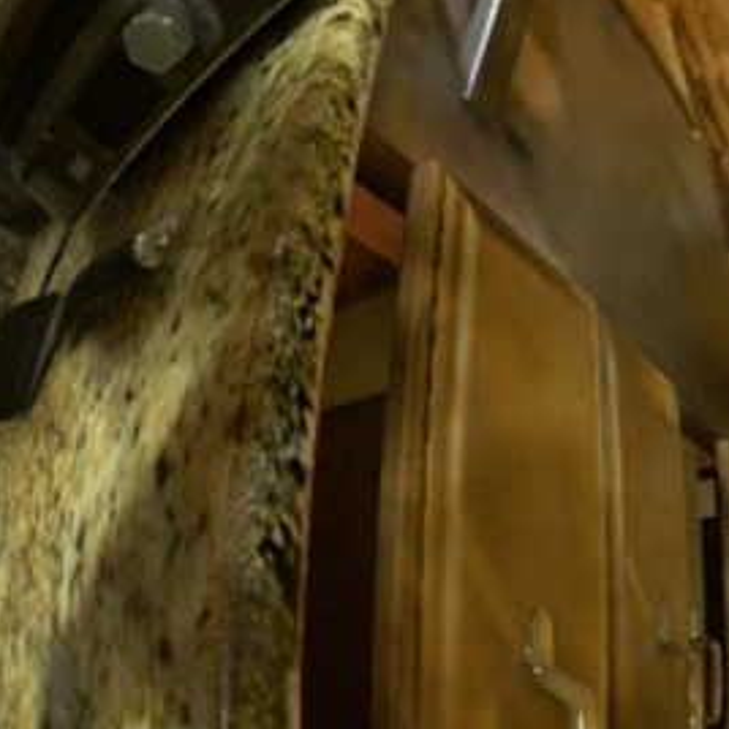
Given 10 centimetres, is the surface at (444, 93) nearer the camera than that?
A) No
B) Yes
Answer:
A
distance camera the surface at (338, 594)
A) 37 centimetres
B) 80 centimetres
Answer:
A
What's the depth of the surface at (629, 142) in this frame?
A) 39 centimetres
B) 118 centimetres
C) 82 centimetres
D) 57 centimetres
Answer:
D
From this vantage point, how far off is the sandwich maker at (74, 44)?
A) 60 centimetres
B) 29 centimetres
Answer:
B
depth from camera for the black spatula at (4, 384)
A) 42 centimetres
B) 59 centimetres
Answer:
A
Tell me the distance between the camera and the surface at (140, 172).
A) 10 centimetres
B) 5 centimetres
C) 37 centimetres
D) 19 centimetres
Answer:
C
From the viewpoint of this shot, is the surface at (210, 96) under 54 centimetres away?
A) No
B) Yes
Answer:
B
Need the farther of the surface at (572, 578) and the surface at (31, 9) from the camera.
A) the surface at (572, 578)
B) the surface at (31, 9)
Answer:
B
